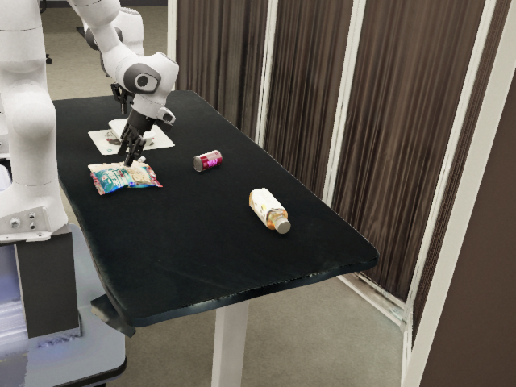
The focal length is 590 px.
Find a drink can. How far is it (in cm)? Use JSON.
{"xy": [204, 161], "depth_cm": 191.1}
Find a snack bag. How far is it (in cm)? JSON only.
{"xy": [117, 179], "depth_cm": 176.5}
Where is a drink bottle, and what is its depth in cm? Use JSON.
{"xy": [263, 205], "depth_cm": 166.5}
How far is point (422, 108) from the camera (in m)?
2.110
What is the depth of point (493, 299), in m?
0.769
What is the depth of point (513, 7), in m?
0.539
